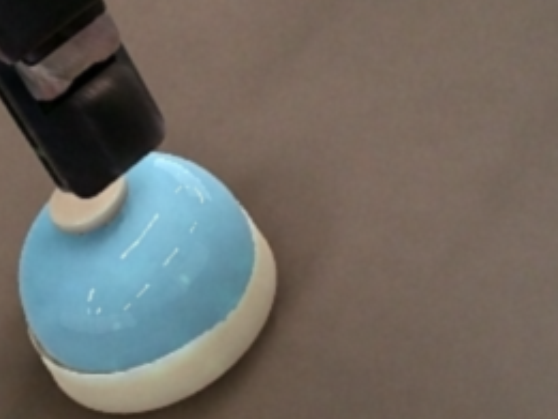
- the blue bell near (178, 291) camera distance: 275 millimeters.
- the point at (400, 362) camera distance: 274 millimeters.
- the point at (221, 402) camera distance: 284 millimeters.
